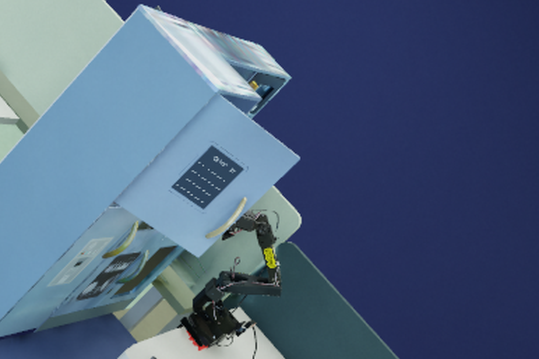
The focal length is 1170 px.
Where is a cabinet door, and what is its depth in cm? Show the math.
Position in the image: (200, 204)
Opposite edges: (157, 231), (258, 125)
Apparent size = sqrt((258 - 157)^2 + (231 - 125)^2) = 146 px
Actual size ≈ 30.4 cm
Depth = focal length * actual size / apparent size = 1170 * 30.4 / 146 = 243.6 cm
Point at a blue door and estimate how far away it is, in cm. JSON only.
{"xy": [117, 229], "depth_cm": 256.0}
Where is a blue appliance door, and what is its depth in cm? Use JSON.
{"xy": [104, 282], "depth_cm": 285.3}
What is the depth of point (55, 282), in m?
2.557
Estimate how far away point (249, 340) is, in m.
2.952
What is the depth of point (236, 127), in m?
2.330
